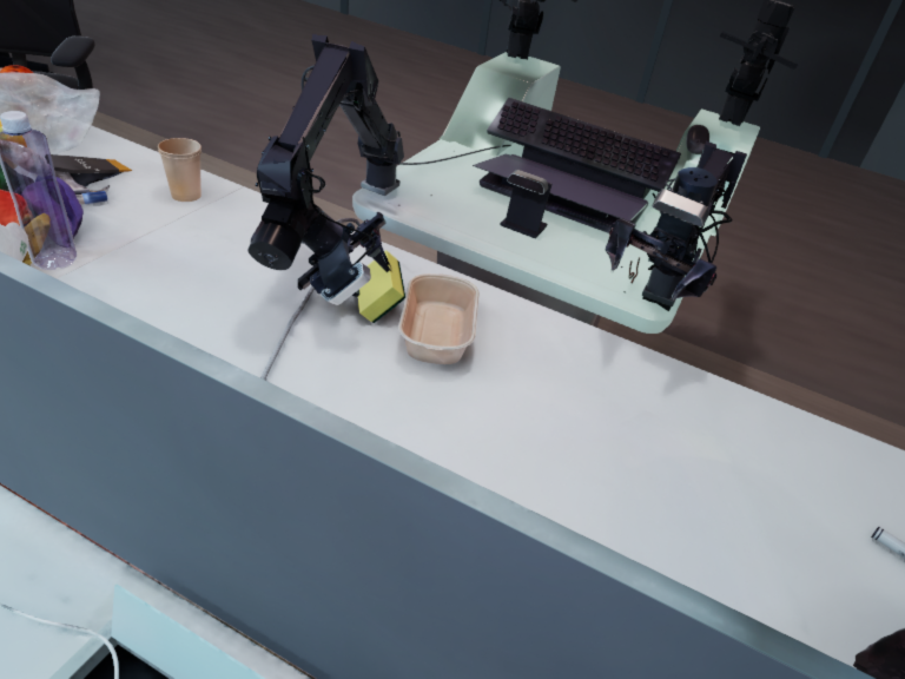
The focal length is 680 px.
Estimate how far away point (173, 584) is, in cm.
65.0
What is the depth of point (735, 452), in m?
0.96
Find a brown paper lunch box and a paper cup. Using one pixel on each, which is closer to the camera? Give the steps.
Brown paper lunch box: pixel (441, 314), depth ≈ 110.3 cm
Paper cup: pixel (184, 185), depth ≈ 124.0 cm
Comparison: 110.3 < 124.0
Closer to the camera: brown paper lunch box
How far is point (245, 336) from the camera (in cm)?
99.5
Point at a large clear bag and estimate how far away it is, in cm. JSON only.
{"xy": [76, 118], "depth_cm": 122.2}
